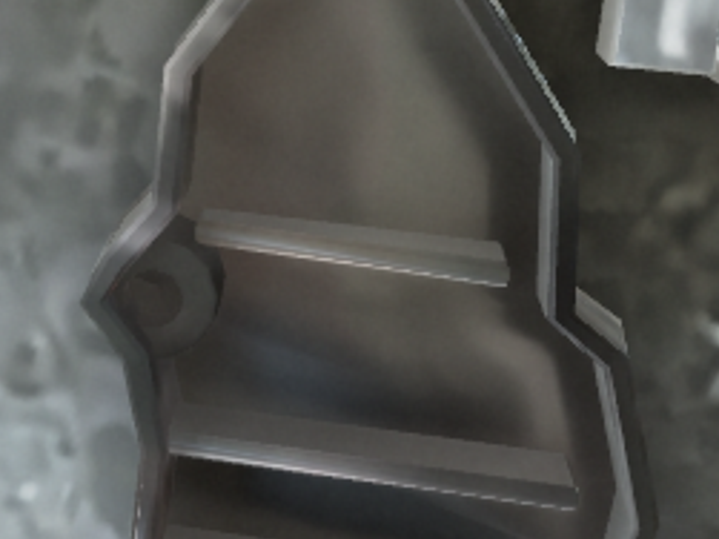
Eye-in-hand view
Input: For this image, determine the depth of the spot at pixel (433, 75).
a. 79 millimetres
b. 344 millimetres
c. 164 millimetres
Output: c.
Input: Estimate the distance between the camera and the spot at pixel (299, 270).
a. 351 millimetres
b. 173 millimetres
Output: b.
Input: Check whether the distance from the camera to the spot at pixel (230, 18) exceeds 75 millimetres.
a. No
b. Yes
Output: b.
